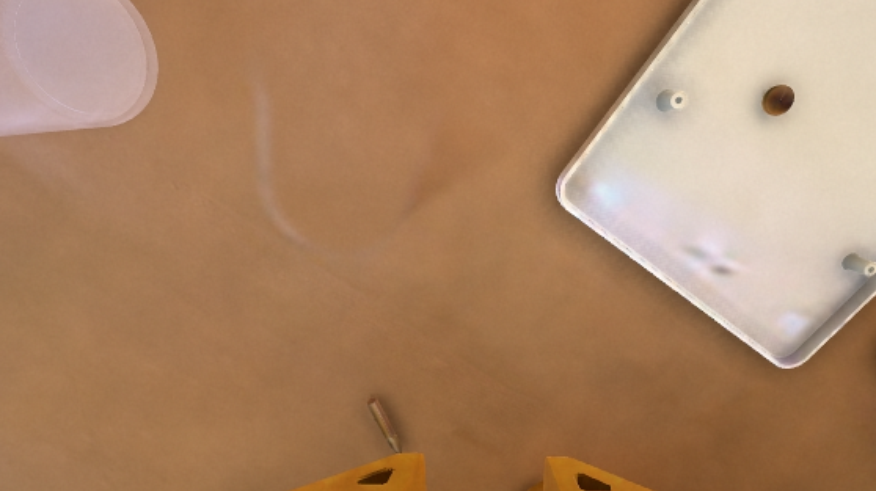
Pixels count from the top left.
Question: Is the spot at (820, 269) inside 5.7 centimeters of the manipulator's finger tips?
(A) Yes
(B) No
Answer: (B) No

Question: Does the hand's line of travel pass the spot at (705, 270) at a distance of 4 centimeters or less?
(A) No
(B) Yes
Answer: (A) No

Question: Sideways move to line up with the spot at (831, 193), please.
(A) 11.0 centimeters to the right
(B) 11.0 centimeters to the left
Answer: (A) 11.0 centimeters to the right

Question: If the hand keeps moving straight where it points, how far until the fingertips are level with the spot at (705, 270)?
(A) 33.4 centimeters
(B) 20.2 centimeters
(C) 12.3 centimeters
(D) 7.4 centimeters
Answer: (D) 7.4 centimeters

Question: How much up-down offset separates the spot at (831, 193) from the TCP's approach line in the tool frame?
(A) 4.0 centimeters down
(B) 4.0 centimeters up
Answer: (B) 4.0 centimeters up

